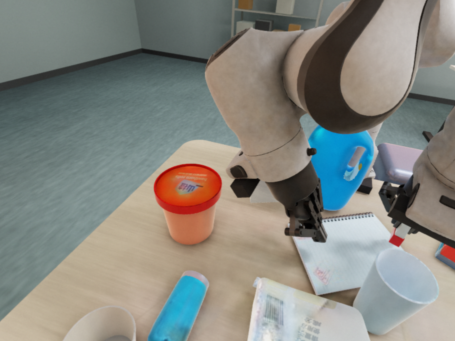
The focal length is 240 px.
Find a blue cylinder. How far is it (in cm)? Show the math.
Position in the image: (186, 307)
Edges: (163, 306), (194, 320)
Size in the image = sqrt((194 - 163)**2 + (320 - 306)**2) = 34 px
Physical size ~ 4.6 cm
Depth = focal length * physical size / size in the image = 240 * 4.6 / 34 = 32.5 cm
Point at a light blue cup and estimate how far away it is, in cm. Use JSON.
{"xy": [406, 291], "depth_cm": 34.5}
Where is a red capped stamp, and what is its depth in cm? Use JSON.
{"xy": [396, 237], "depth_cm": 44.0}
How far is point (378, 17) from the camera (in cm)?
17.9
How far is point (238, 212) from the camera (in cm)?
52.5
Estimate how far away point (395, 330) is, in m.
0.360
